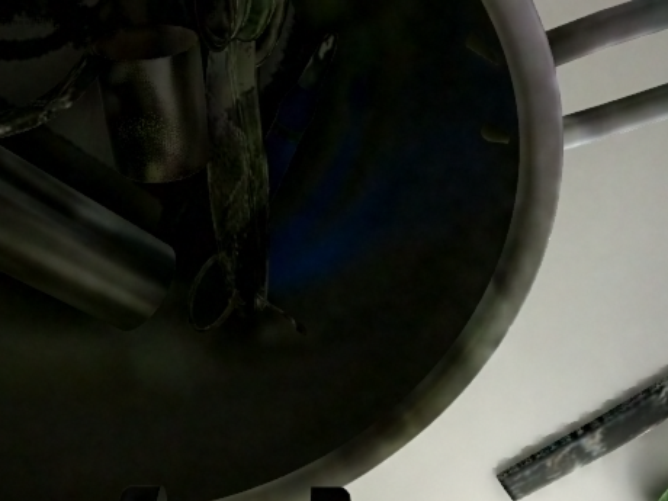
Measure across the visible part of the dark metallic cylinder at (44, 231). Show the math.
Real size: about 3.2 cm
Edge pixels: (20, 281), (68, 185)
Apparent size = sqrt((68 - 20)^2 + (281 - 185)^2) = 107 px
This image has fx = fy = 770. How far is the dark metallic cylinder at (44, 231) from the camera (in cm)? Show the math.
Distance from the camera = focal length * real size / apparent size = 770 * 3.2 / 107 = 23.0 cm
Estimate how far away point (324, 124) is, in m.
0.261
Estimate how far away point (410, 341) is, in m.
0.213
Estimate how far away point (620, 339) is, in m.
0.379
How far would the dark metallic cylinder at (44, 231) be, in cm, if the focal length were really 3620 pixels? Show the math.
Distance from the camera = focal length * real size / apparent size = 3620 * 3.2 / 107 = 108.3 cm
